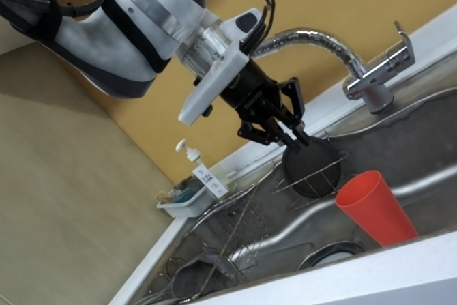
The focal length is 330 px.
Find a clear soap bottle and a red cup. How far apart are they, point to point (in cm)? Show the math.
Clear soap bottle: at (211, 178), depth ≈ 94.5 cm
Red cup: at (374, 194), depth ≈ 52.5 cm
Gap in the image plane ≈ 30.4 cm
Depth gap = 94.5 − 52.5 = 42.0 cm
Total distance = √(gap in the image plane² + depth gap²) = √(30.4² + 42.0²) = 51.8 cm
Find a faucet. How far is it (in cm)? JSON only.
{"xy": [361, 85], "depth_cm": 65.3}
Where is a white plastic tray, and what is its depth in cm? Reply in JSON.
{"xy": [201, 200], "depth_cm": 100.3}
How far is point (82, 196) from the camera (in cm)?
96.2
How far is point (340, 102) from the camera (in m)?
0.819
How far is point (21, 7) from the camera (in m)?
0.285
